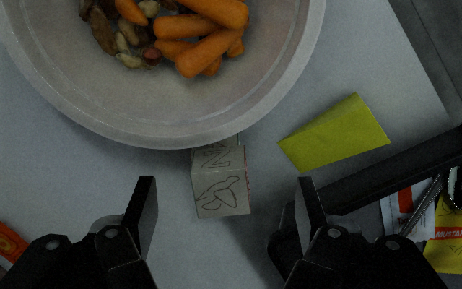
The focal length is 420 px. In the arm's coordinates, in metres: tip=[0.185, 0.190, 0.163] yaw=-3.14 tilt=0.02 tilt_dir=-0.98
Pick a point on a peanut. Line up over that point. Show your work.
Peanut: at (151, 9)
Spot straight below the gripper: (227, 117)
Gap right in the picture ~ -0.042 m
Gap up in the picture ~ 0.069 m
Picture right, in the arm's axes = (cos(yaw), sin(yaw)) = (cos(-3.14), sin(-3.14)) = (-1.000, -0.002)
Picture up, in the arm's axes = (-sin(yaw), cos(yaw)) = (0.002, -1.000)
Move = gap right * picture right + gap up * picture up = -0.042 * (-1.000, -0.002) + 0.069 * (0.002, -1.000) = (0.042, -0.069) m
New position = tip + move = (0.185, 0.190) + (0.042, -0.069) = (0.227, 0.121) m
Distance to move = sqrt(0.042**2 + (-0.069)**2) = 0.081 m
Already lined up (within 0.02 m)? 0.081 >= 0.02, so no
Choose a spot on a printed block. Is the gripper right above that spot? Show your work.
Printed block: at (225, 185)
Spot straight below the gripper: (227, 117)
Gap right in the picture ~ 0.000 m
Gap up in the picture ~ -0.016 m
Picture right, in the arm's axes = (cos(yaw), sin(yaw)) = (cos(-3.14), sin(-3.14)) = (-1.000, -0.002)
Picture up, in the arm's axes = (-sin(yaw), cos(yaw)) = (0.002, -1.000)
Move = gap right * picture right + gap up * picture up = 0.000 * (-1.000, -0.002) + (-0.016) * (0.002, -1.000) = (0.000, 0.016) m
New position = tip + move = (0.185, 0.190) + (0.000, 0.016) = (0.185, 0.206) m
Distance to move = sqrt(0.000**2 + 0.016**2) = 0.016 m
Lined up (within 0.02 m)? 0.016 < 0.02, so yes
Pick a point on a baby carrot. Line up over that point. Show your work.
Baby carrot: at (183, 63)
Spot straight below the gripper: (227, 117)
Gap right in the picture ~ -0.023 m
Gap up in the picture ~ 0.044 m
Picture right, in the arm's axes = (cos(yaw), sin(yaw)) = (cos(-3.14), sin(-3.14)) = (-1.000, -0.002)
Picture up, in the arm's axes = (-sin(yaw), cos(yaw)) = (0.002, -1.000)
Move = gap right * picture right + gap up * picture up = -0.023 * (-1.000, -0.002) + 0.044 * (0.002, -1.000) = (0.023, -0.044) m
New position = tip + move = (0.185, 0.190) + (0.023, -0.044) = (0.208, 0.146) m
Distance to move = sqrt(0.023**2 + (-0.044)**2) = 0.050 m
Already lined up (within 0.02 m)? 0.050 >= 0.02, so no
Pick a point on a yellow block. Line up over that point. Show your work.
Yellow block: at (339, 140)
Spot straight below the gripper: (227, 117)
Gap right in the picture ~ 0.071 m
Gap up in the picture ~ -0.009 m
Picture right, in the arm's axes = (cos(yaw), sin(yaw)) = (cos(-3.14), sin(-3.14)) = (-1.000, -0.002)
Picture up, in the arm's axes = (-sin(yaw), cos(yaw)) = (0.002, -1.000)
Move = gap right * picture right + gap up * picture up = 0.071 * (-1.000, -0.002) + (-0.009) * (0.002, -1.000) = (-0.071, 0.009) m
New position = tip + move = (0.185, 0.190) + (-0.071, 0.009) = (0.114, 0.199) m
Distance to move = sqrt((-0.071)**2 + 0.009**2) = 0.072 m
Already lined up (within 0.02 m)? 0.072 >= 0.02, so no
